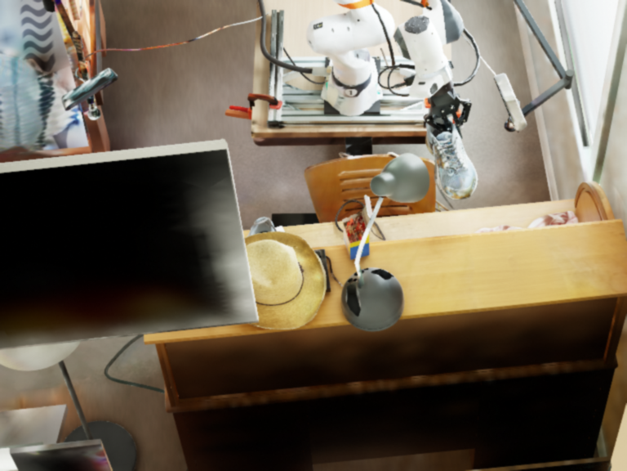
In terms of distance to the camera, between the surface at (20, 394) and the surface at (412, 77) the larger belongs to the surface at (20, 394).
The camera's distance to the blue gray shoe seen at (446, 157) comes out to 455 centimetres.
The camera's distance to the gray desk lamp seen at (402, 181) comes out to 421 centimetres.
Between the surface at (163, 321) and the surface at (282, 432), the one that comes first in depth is the surface at (163, 321).
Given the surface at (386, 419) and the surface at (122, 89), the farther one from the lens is the surface at (122, 89).
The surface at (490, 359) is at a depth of 478 centimetres.
